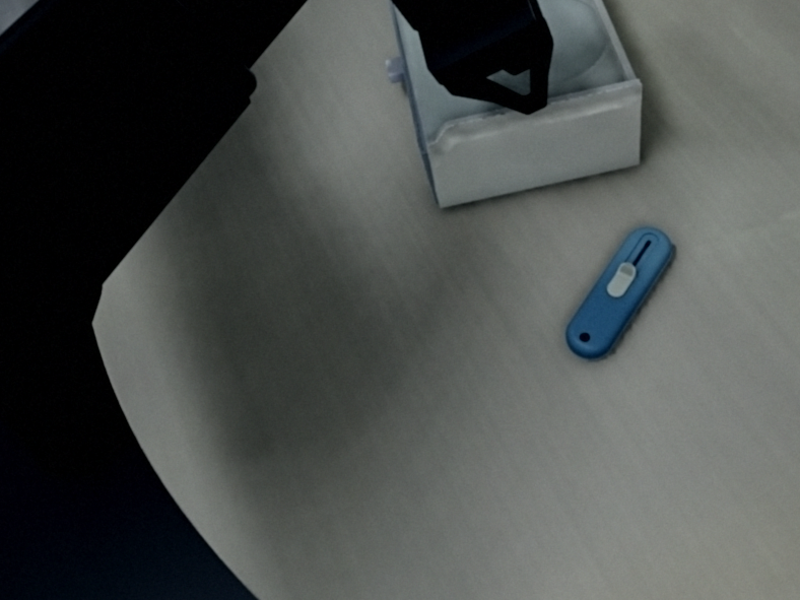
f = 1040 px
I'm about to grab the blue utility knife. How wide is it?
3.0 centimeters
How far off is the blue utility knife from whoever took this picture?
65.7 centimeters
